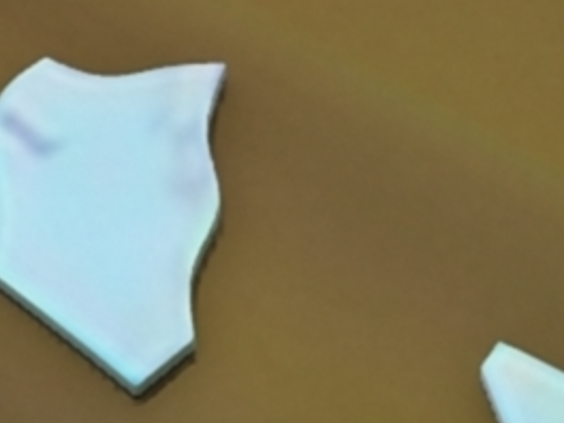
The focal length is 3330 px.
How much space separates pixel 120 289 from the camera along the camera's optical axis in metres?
0.421

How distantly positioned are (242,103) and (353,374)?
50 millimetres

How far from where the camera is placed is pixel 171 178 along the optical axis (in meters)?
0.434

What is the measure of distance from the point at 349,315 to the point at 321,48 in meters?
0.048

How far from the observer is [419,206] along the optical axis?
0.435 meters

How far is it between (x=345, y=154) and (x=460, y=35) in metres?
0.028

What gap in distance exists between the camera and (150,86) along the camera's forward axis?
44.5 cm

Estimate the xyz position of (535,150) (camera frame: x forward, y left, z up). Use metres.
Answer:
(0.442, -0.034, 0.008)

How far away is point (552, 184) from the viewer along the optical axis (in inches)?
17.24

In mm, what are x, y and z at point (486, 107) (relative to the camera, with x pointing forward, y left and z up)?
(447, -27, 14)

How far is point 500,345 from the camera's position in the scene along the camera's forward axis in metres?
0.414

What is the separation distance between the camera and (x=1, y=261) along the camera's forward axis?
424 mm

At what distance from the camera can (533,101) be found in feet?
1.471

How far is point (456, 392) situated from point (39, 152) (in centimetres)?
6.5

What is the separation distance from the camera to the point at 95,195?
43.2 centimetres

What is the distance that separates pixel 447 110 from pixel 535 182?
0.057 ft

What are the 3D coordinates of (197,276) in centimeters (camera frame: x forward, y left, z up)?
(42.7, 1.1, -0.8)
